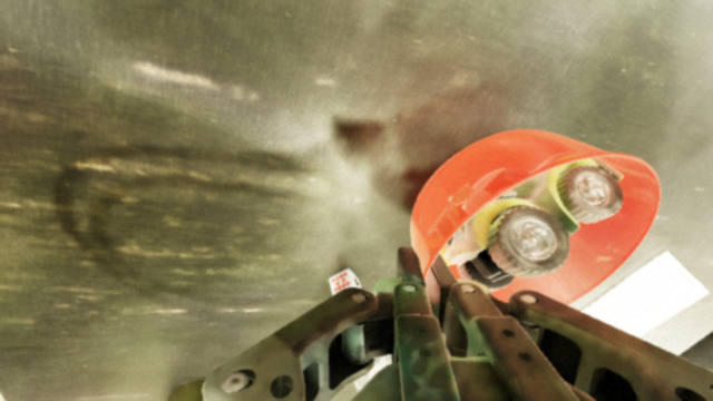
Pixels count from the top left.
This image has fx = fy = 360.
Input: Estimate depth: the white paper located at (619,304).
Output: 37.4 cm
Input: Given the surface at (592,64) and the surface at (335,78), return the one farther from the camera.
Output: The surface at (592,64)
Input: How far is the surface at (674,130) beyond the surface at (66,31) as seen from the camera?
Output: 10.7 cm
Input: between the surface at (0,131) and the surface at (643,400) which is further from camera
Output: The surface at (0,131)
